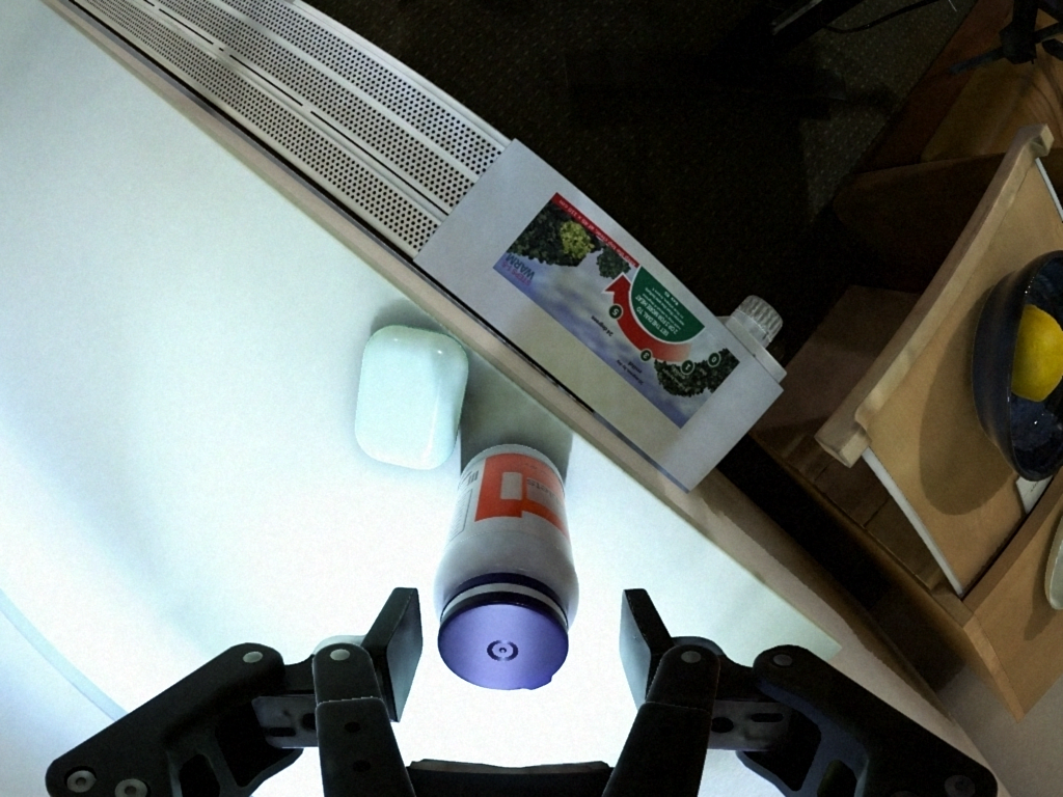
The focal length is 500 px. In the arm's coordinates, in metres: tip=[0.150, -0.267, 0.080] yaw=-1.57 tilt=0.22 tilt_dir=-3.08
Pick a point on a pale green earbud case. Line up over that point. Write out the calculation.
Pale green earbud case: at (421, 389)
Spot straight below the gripper: (522, 479)
Offset right in the picture ≈ -0.039 m
Offset up in the picture ≈ 0.048 m
Picture right, in the arm's axes = (cos(yaw), sin(yaw)) = (cos(-1.57), sin(-1.57)) = (0.001, -1.000)
Picture up, in the arm's axes = (-sin(yaw), cos(yaw)) = (1.000, 0.001)
Move = offset right × picture right + offset up × picture up = -0.039 × (0.001, -1.000) + 0.048 × (1.000, 0.001) = (0.048, 0.039) m
Target = tip + move = (0.150, -0.267) + (0.048, 0.039) = (0.198, -0.228) m
Distance to move = √(0.048² + 0.039²) = 0.062 m
Lined up to begin with (within 0.02 m)? 0.062 ≥ 0.02, so no
